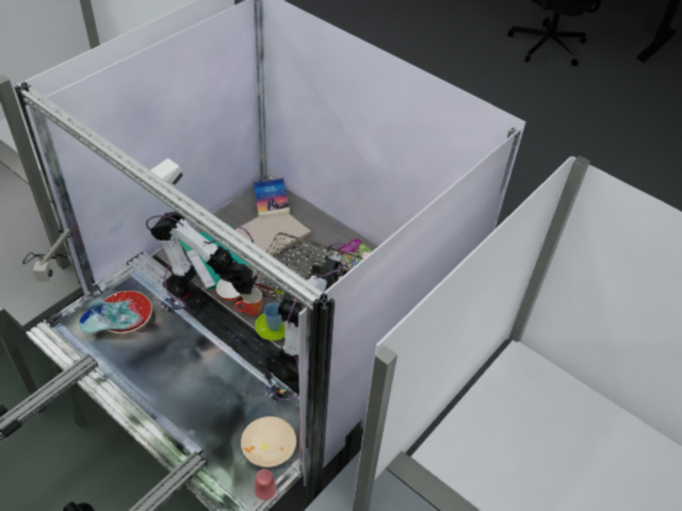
What's the 3D distance point x=108, y=323 to the beige plate @ x=264, y=442? (in metres) A rough figure will do. 0.8 meters.
What's the 3D distance the orange mug @ x=250, y=303 to the dusty red cup @ x=265, y=487? (in metres) A rough figure will do. 0.8 meters.
What's the 3D distance the red plate @ x=144, y=305 to point x=190, y=328? (in metres) A rough figure will do. 0.2 meters.
What's the 3D distance point x=115, y=394 to point x=255, y=233? (in metres) A rough figure will do. 1.0 meters.
What's the 3D distance point x=207, y=315 to point x=366, y=250? (in metres) A rough figure will do. 0.8 meters.
The dusty red cup @ x=265, y=487 and point x=366, y=250: which of them is farther from the lens? Point x=366, y=250.
Depth to the beige plate @ x=264, y=442, please. (in metres) A rough figure will do. 2.7 meters.
I need to know which of point x=115, y=394 and point x=255, y=233 is farther from the camera. Point x=255, y=233.
